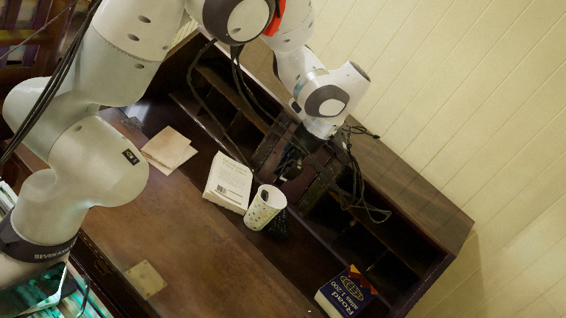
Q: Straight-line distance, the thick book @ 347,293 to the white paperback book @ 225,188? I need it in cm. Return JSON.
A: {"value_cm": 44}
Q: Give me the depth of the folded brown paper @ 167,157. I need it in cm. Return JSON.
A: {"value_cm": 136}
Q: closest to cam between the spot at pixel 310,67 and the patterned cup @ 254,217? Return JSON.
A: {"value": "spot at pixel 310,67"}
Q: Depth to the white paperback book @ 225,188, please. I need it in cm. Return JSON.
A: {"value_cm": 137}
